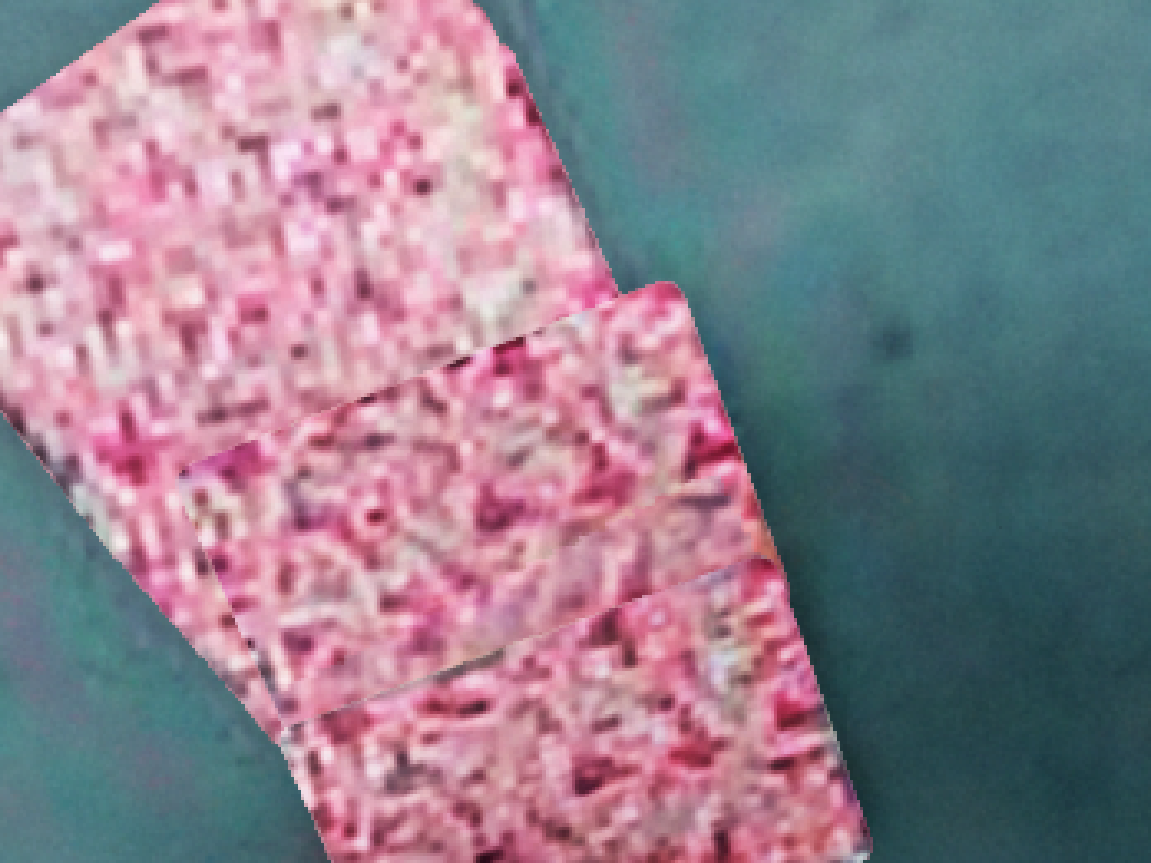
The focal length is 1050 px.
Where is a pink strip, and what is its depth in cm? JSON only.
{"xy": [140, 196], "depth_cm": 16.3}
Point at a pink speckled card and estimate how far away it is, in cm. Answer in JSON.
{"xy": [636, 811], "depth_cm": 17.6}
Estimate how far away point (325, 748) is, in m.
0.172
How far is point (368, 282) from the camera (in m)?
0.165
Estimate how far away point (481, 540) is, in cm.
17.0
